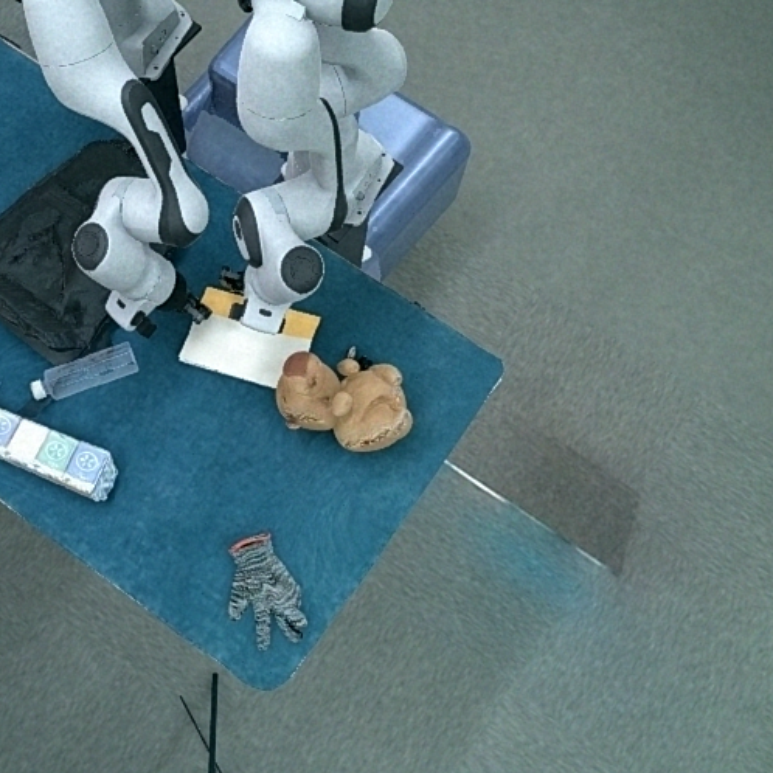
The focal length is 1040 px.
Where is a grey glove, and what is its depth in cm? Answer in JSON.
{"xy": [253, 573], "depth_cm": 174.3}
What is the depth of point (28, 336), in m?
1.82
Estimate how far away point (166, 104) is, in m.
2.18
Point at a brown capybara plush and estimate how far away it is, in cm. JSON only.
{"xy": [303, 385], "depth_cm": 169.9}
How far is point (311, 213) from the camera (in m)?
1.59
